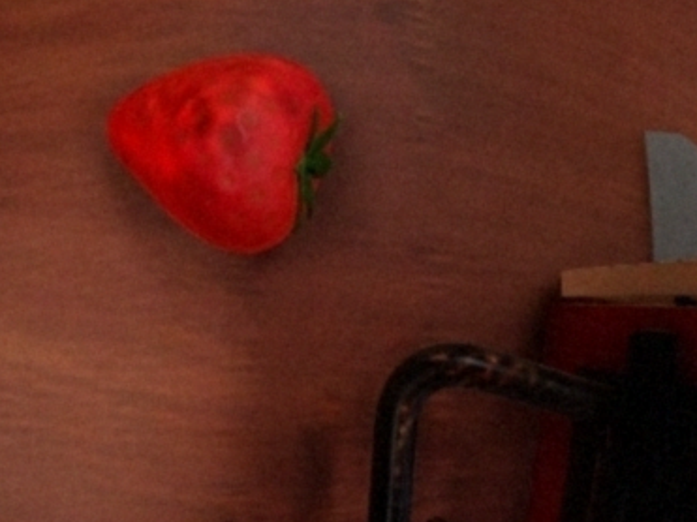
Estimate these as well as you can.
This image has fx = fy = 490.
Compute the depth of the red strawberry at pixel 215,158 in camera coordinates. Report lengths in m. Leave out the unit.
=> 0.072
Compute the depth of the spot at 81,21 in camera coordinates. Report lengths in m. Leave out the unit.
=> 0.105
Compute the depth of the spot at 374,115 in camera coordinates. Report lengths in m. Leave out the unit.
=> 0.124
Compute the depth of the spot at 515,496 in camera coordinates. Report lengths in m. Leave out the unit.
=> 0.127
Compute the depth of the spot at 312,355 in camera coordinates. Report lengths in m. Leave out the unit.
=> 0.114
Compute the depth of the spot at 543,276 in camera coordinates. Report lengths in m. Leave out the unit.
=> 0.134
